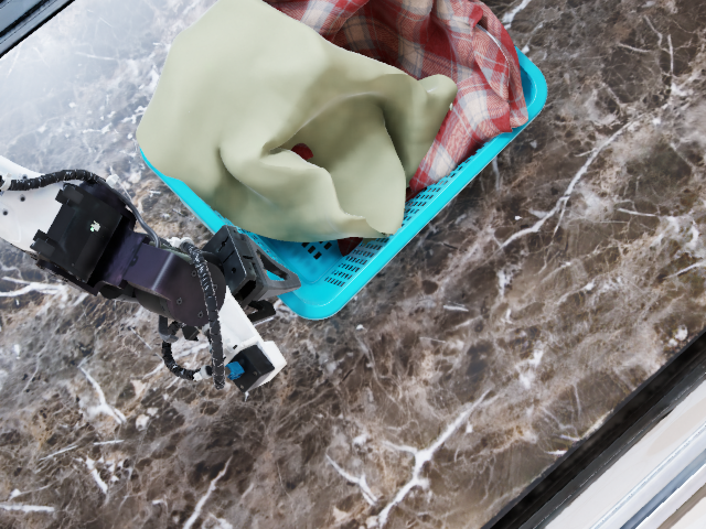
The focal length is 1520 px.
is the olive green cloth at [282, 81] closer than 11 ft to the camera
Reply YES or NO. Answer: YES.
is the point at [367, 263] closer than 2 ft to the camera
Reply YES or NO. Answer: NO.
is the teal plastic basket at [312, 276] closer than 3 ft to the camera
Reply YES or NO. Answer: NO.
